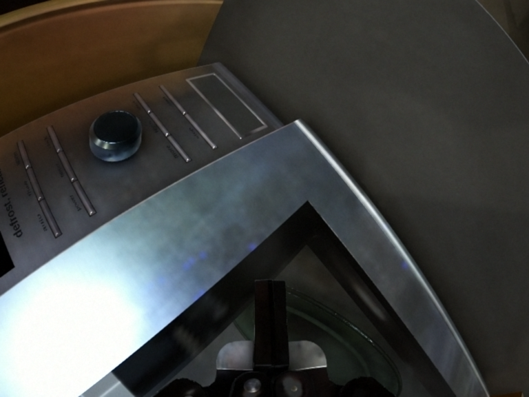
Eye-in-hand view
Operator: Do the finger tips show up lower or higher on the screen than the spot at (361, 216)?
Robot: In the image, the finger tips appear lower than the spot at (361, 216).
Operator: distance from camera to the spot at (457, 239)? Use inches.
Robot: It's roughly 6.5 in from the lens.
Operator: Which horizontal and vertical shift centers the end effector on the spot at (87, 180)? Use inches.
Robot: You'd go 3.6 in to the left and 1.5 in up.
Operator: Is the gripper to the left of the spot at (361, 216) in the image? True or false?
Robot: True
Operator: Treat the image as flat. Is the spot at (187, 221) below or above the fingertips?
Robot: In the image, the spot at (187, 221) is above the fingertips.
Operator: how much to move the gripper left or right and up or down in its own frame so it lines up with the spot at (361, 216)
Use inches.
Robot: To center the spot at (361, 216) on the tool axis, the gripper moves 2.6 in to the right and 0.5 in down.
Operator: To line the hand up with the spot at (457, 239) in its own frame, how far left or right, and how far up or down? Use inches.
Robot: To line the gripper up with the spot at (457, 239) in its own frame, it should move 5.9 in to the right and 1.0 in down.
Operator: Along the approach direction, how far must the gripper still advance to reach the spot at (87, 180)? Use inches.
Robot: About 1.3 in along the axis.
